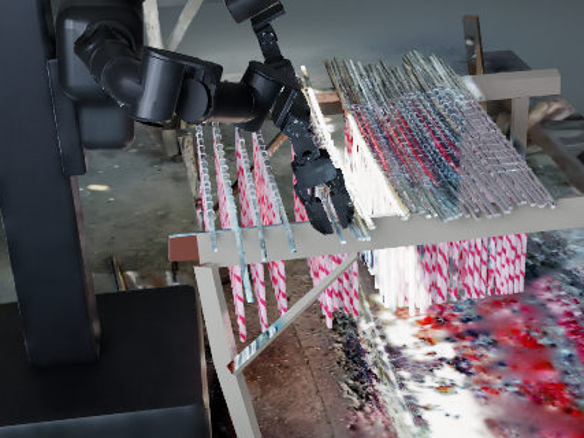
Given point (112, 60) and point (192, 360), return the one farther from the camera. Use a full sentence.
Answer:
Checking point (112, 60) against point (192, 360), the farther from the camera turns out to be point (192, 360).
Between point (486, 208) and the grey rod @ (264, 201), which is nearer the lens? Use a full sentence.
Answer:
The nearer to the camera, of the grey rod @ (264, 201) and point (486, 208), is point (486, 208).
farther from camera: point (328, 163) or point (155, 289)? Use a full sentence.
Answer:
Looking at point (328, 163) and point (155, 289), the one further back is point (155, 289).
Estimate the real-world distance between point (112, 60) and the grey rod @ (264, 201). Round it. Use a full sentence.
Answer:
From point (112, 60) to the grey rod @ (264, 201) it is 0.9m.
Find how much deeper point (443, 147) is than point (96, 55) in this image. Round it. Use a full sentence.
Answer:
With point (96, 55) set to zero depth, point (443, 147) sits at 0.6m.
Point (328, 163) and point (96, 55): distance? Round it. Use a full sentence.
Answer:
The estimated distance from point (96, 55) to point (328, 163) is 0.5m.
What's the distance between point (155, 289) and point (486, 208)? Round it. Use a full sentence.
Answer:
The distance separating point (155, 289) and point (486, 208) is roughly 1.0m.
